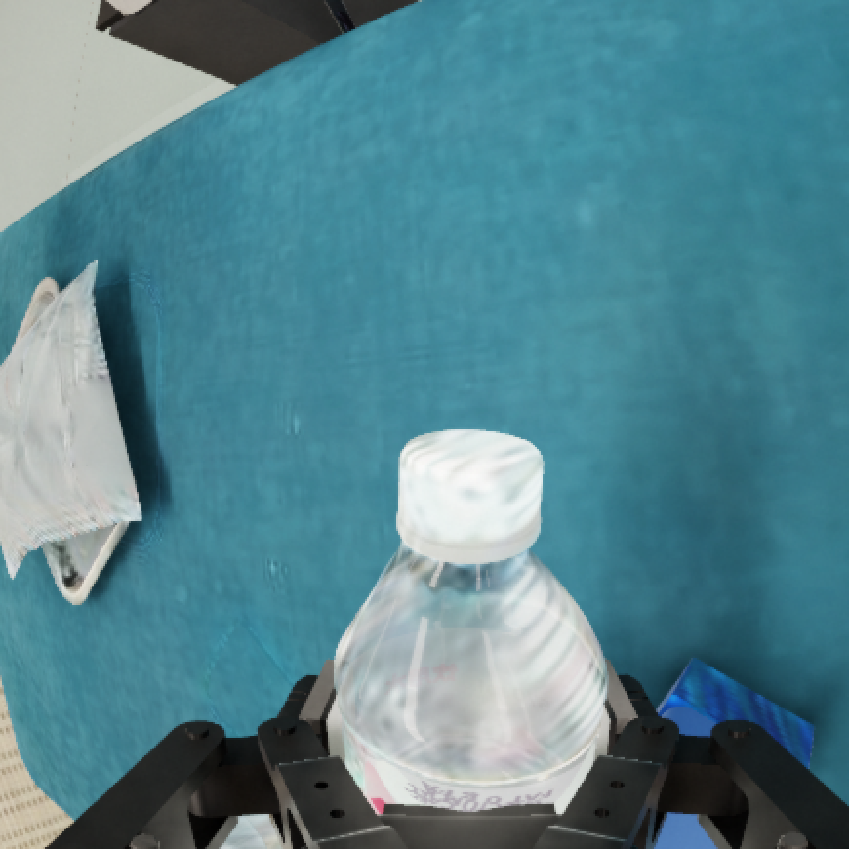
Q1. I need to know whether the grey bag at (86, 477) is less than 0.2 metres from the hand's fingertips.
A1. No

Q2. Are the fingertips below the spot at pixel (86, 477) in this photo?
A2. Yes

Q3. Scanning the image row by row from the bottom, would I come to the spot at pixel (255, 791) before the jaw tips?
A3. Yes

